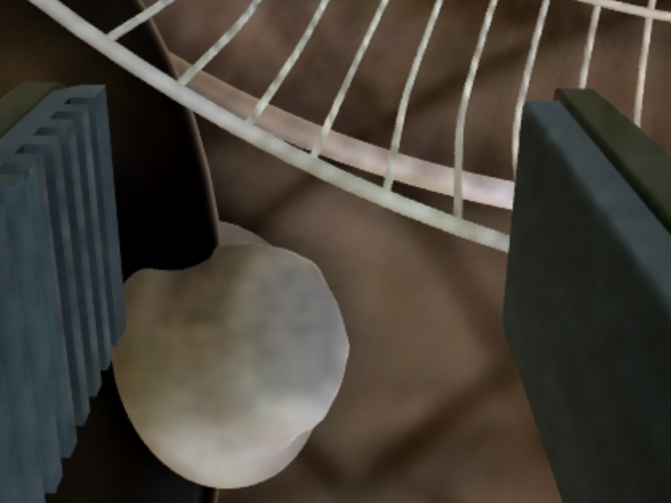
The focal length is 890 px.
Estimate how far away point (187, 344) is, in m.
0.149
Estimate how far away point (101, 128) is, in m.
0.077
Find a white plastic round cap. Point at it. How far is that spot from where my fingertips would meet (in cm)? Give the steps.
Where the fingertips would meet: at (309, 214), depth ≈ 8.3 cm
White plastic round cap: at (242, 388), depth ≈ 14.7 cm
Forward = object depth - fingertip depth = 14.7 - 8.3 = 6.4 cm
Right of the fingertips ≈ -1.3 cm
Down from the fingertips ≈ 3.0 cm
Total distance = sqrt(forward^2 + right^2 + down^2) = sqrt(6.4^2 + (-1.3)^2 + 3.0^2) = 7.2 cm
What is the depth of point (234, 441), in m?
0.155
